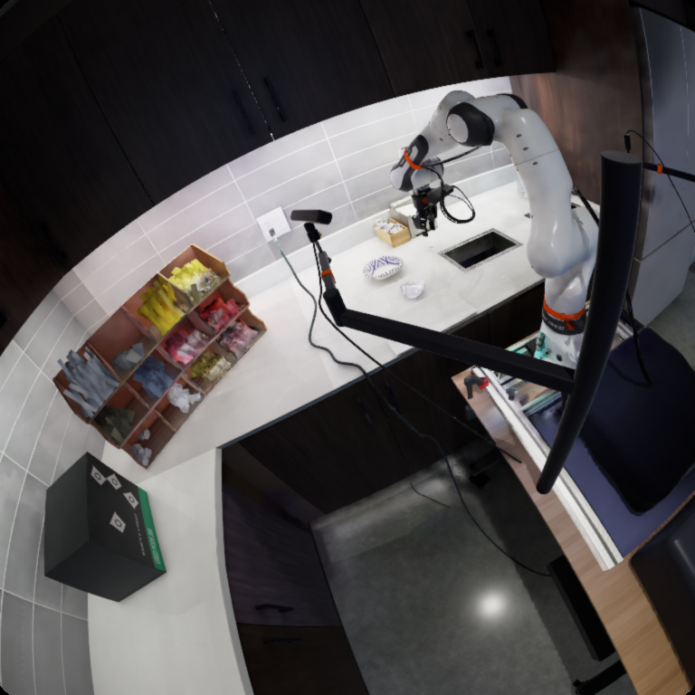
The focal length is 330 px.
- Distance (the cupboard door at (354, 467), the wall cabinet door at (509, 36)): 71.1 inches.
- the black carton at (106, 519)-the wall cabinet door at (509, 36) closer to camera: The black carton.
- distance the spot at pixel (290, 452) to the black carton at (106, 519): 24.3 inches.
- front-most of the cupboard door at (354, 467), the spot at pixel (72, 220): The spot at pixel (72, 220).
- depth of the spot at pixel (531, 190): 22.0 inches.
